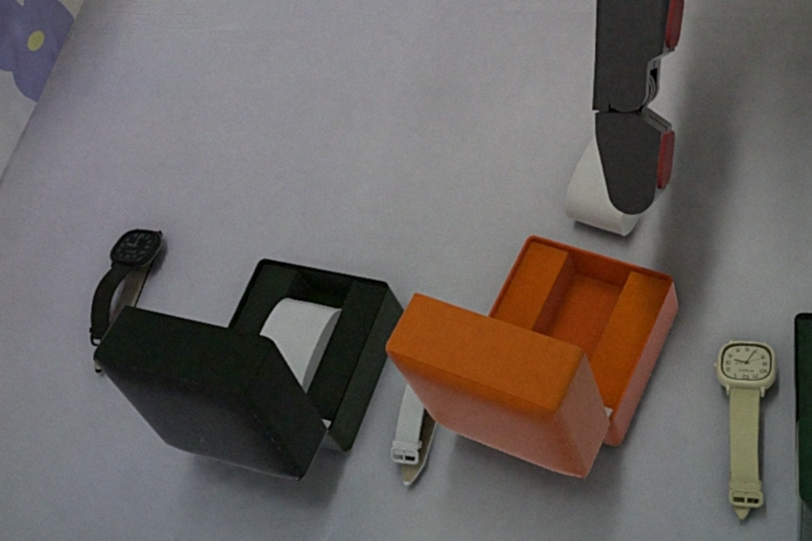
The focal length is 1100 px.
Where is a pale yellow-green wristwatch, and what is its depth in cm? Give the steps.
Pixel: (734, 371)
Opposite edges: (745, 341), (745, 517)
Apparent span = 517 - 341 = 176 px
Physical span ≈ 10.5 cm
Distance from the camera = focal length * physical span / apparent span = 1100 * 10.5 / 176 = 65.6 cm
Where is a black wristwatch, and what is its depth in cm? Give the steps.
Pixel: (139, 251)
Opposite edges: (102, 278), (141, 293)
Apparent span = sqrt((141 - 102)^2 + (293 - 278)^2) = 42 px
Physical span ≈ 3.1 cm
Distance from the camera = focal length * physical span / apparent span = 1100 * 3.1 / 42 = 81.2 cm
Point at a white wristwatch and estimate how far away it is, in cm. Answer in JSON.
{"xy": [421, 433], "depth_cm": 69.3}
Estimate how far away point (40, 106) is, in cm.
94.0
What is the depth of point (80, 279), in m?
0.828
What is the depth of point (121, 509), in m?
0.717
